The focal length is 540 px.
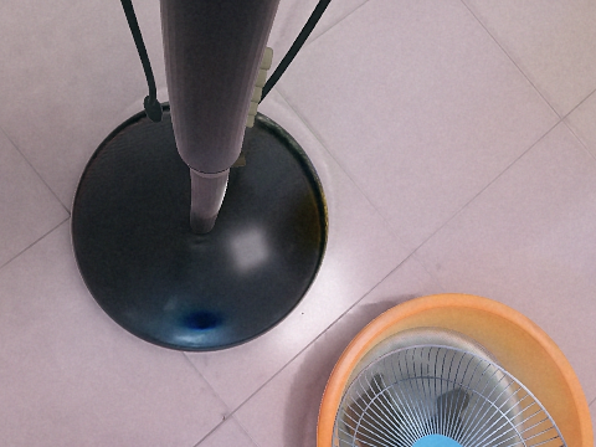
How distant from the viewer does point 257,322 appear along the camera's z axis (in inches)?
32.82

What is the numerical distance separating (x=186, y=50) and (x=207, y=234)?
0.592 metres

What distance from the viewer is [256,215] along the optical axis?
0.838 meters

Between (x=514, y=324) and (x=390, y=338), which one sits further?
(x=390, y=338)

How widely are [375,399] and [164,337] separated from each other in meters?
0.344

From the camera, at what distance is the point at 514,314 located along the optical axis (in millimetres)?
821

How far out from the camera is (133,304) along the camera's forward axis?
799mm

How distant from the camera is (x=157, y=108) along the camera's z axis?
18.41 inches

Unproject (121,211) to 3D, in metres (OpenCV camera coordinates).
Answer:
(-0.268, -0.018, 0.807)

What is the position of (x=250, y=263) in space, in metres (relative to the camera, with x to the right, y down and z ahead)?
(-0.074, 0.062, 0.828)

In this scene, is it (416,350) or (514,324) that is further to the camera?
(416,350)

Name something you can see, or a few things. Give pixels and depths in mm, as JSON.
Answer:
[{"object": "wire fan guard", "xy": [441, 442], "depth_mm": 806}]

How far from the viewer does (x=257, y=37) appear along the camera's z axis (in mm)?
234

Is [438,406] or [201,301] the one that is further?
[438,406]

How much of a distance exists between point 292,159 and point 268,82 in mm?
500

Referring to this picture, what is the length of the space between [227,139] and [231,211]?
0.476 metres

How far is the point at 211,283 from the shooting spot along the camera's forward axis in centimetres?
81.3

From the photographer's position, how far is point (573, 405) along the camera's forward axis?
821mm
